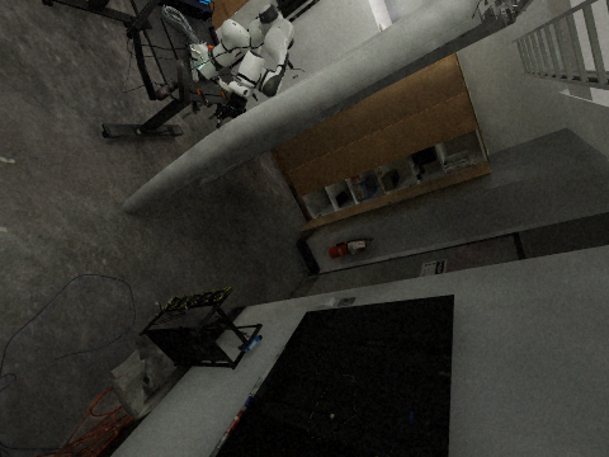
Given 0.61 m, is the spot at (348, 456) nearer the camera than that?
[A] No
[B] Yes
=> [A] No
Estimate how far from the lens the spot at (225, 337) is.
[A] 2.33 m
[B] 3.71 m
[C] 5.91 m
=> [A] 2.33 m
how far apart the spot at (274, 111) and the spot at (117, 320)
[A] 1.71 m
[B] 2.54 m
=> [A] 1.71 m
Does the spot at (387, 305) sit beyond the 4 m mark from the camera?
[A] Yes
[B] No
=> [B] No
